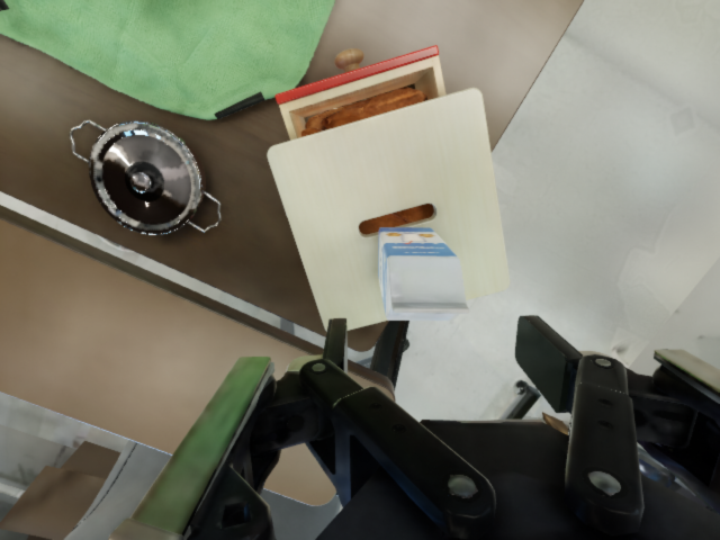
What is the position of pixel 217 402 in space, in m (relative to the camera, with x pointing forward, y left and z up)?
(0.092, 0.035, -0.032)

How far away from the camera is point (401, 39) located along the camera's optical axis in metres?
0.33

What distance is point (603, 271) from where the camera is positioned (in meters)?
1.17

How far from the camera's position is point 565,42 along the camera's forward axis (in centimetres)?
96.3

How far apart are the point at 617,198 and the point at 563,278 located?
0.891 ft

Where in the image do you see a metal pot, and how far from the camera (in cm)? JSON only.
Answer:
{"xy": [218, 212], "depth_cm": 35.8}

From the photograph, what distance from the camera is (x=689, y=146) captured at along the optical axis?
1.05 m

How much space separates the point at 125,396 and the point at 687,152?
1.41m

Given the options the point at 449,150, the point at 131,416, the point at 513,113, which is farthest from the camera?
the point at 513,113

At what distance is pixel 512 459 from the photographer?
0.08 metres

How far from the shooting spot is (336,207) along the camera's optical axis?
0.27 meters

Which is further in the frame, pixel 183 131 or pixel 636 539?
pixel 183 131

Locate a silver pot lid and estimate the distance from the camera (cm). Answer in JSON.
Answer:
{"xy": [145, 199], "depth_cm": 34.5}

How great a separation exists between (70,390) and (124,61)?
0.28 metres

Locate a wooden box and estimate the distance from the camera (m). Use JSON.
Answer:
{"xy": [441, 146], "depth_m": 0.259}

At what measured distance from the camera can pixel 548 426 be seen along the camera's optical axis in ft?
0.30

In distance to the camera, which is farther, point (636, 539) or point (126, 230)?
point (126, 230)

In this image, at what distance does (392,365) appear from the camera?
36.2 centimetres

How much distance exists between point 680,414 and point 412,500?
0.286ft

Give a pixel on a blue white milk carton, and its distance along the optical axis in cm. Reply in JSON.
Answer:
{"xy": [410, 263], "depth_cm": 20.1}

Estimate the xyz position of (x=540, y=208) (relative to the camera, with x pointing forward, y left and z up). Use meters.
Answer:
(1.101, -0.526, 0.179)
